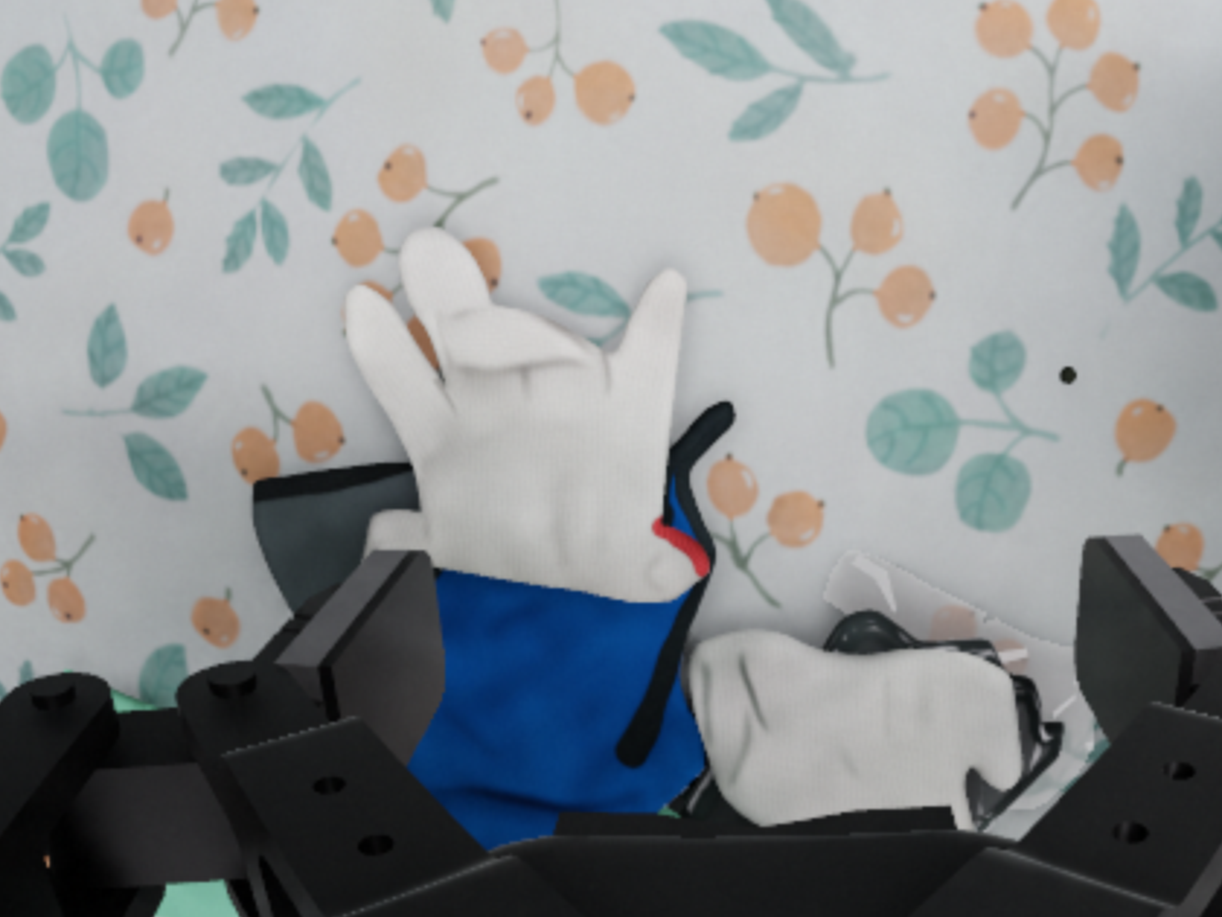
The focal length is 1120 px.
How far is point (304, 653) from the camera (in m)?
0.107
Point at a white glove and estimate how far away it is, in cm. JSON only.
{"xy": [583, 417], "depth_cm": 39.2}
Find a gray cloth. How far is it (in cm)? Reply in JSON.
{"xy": [318, 522], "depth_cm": 40.1}
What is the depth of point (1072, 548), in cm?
41.1
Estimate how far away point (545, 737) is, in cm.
40.6
